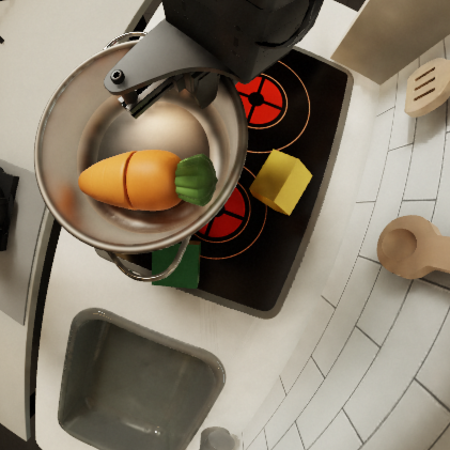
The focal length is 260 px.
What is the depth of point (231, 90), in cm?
12.1
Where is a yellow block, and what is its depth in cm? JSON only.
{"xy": [277, 172], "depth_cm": 19.5}
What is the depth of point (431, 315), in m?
0.094
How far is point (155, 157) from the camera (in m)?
0.139
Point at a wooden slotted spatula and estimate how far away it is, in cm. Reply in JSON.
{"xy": [428, 86], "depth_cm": 10.9}
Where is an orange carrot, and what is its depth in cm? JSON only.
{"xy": [111, 183], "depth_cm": 14.2}
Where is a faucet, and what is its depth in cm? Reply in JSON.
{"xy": [213, 444], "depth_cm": 21.3}
